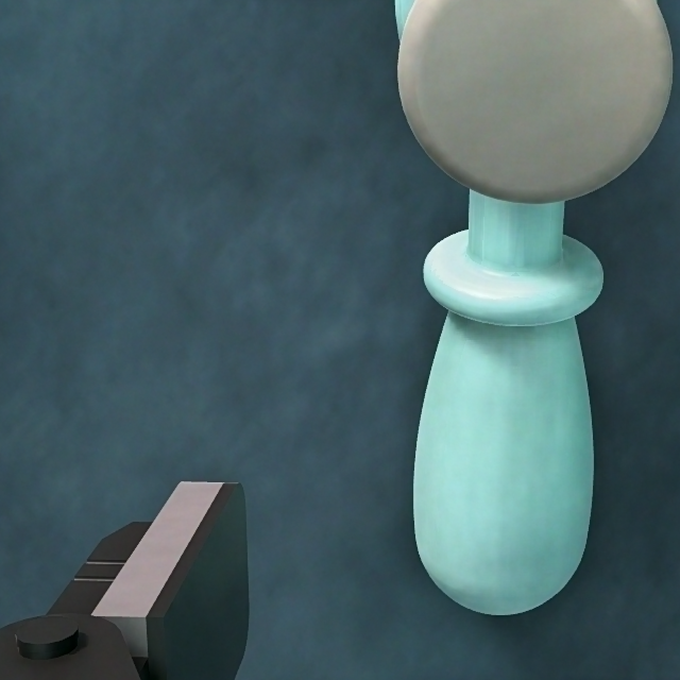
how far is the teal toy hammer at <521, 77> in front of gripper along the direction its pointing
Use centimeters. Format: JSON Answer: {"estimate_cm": 1.7}
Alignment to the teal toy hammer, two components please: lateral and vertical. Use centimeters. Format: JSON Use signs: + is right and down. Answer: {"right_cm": 0.4, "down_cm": -5.6}
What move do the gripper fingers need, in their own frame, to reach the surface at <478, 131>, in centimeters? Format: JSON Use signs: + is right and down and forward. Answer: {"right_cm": -0.1, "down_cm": -5.0, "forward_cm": 1.9}
